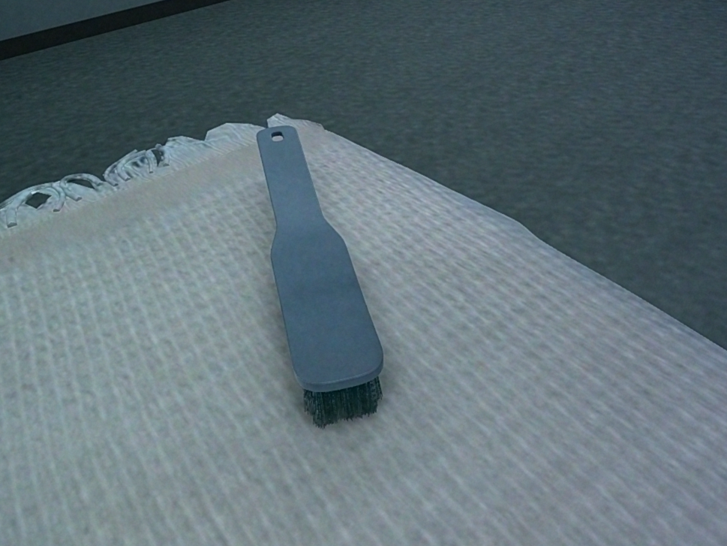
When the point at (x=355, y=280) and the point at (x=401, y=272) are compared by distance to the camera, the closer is the point at (x=355, y=280).
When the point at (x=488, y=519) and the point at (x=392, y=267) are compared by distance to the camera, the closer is the point at (x=488, y=519).
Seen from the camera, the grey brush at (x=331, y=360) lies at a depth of two hundred sixty-seven millimetres.
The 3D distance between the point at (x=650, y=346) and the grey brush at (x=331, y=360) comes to one hundred forty-eight millimetres.
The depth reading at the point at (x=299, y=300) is two hundred ninety-eight millimetres.
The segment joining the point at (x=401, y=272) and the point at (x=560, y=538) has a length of one hundred sixty-six millimetres.
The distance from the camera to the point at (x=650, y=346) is three hundred one millimetres.
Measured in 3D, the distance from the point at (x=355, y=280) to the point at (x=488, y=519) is one hundred nineteen millimetres.
